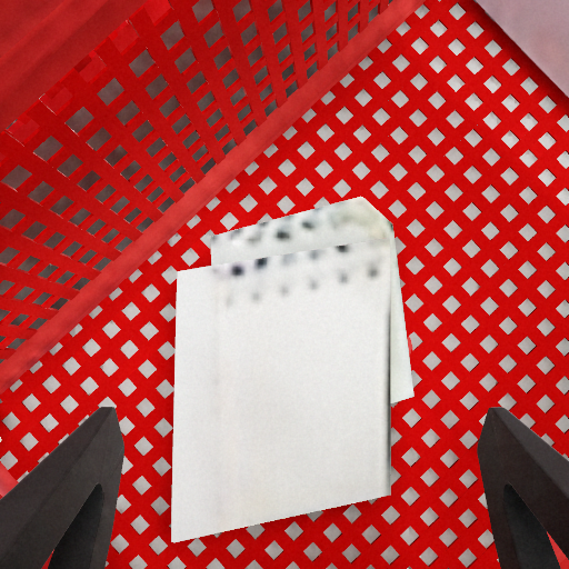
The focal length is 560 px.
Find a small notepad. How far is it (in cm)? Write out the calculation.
Location: (260, 363)
Edge pixels: (262, 222), (298, 515)
Size in pixels = sqrt((298 - 262)**2 + (515 - 222)**2) = 295 px
True size ~ 8.4 cm
Depth = focal length * true size / size in pixels = 560 * 8.4 / 295 = 15.9 cm
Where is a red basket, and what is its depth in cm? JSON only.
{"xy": [49, 32], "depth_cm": 8.9}
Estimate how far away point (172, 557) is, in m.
0.166
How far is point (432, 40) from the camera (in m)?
0.176
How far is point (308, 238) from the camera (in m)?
0.171
